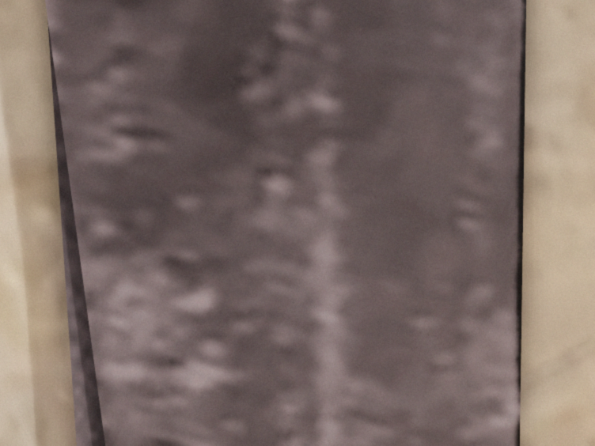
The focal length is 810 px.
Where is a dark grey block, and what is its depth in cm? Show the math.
Position in the image: (255, 45)
Opposite edges: (57, 170), (523, 170)
Apparent span = 523 − 57 = 466 px
Actual span ≈ 6.6 cm
Depth = focal length × actual span / apparent span = 810 × 6.6 / 466 = 11.5 cm
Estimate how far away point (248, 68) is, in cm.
11.3
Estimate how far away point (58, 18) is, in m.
0.111
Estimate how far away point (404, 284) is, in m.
0.118
